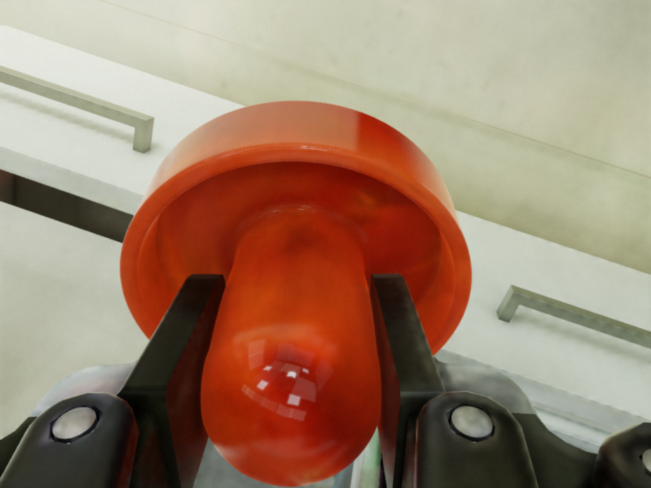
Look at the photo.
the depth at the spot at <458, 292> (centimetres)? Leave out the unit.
10.2
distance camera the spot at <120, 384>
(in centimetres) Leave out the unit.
6.8
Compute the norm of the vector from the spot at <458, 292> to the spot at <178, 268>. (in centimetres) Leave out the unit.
6.5
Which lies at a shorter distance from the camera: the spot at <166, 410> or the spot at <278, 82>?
spot at <166, 410>
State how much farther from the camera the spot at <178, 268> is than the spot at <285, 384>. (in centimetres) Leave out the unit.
4.4
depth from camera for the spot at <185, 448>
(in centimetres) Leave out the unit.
7.2
